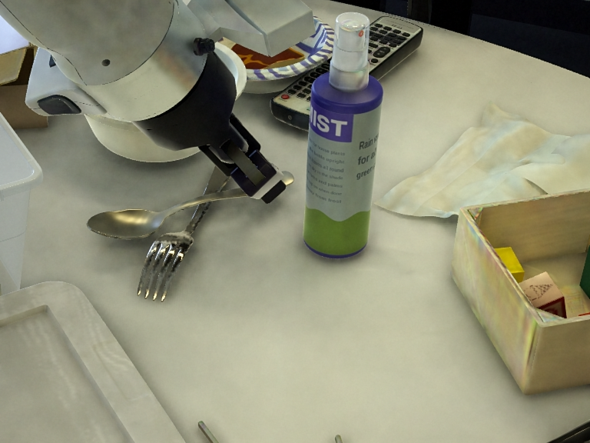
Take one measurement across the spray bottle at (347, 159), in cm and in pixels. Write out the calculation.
True size ≈ 5.0 cm
Edge pixels: (307, 157), (375, 161)
Size in the image = √((375 − 307)² + (161 − 157)²) = 68 px
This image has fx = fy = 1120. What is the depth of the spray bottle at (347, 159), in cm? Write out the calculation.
Depth = focal length × true size / size in the image = 1120 × 5.0 / 68 = 82.4 cm
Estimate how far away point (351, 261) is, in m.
0.853
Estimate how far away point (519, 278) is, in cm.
80.2
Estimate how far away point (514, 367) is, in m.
0.755
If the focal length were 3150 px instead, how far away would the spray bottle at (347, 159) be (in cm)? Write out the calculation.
Depth = focal length × true size / size in the image = 3150 × 5.0 / 68 = 231.6 cm
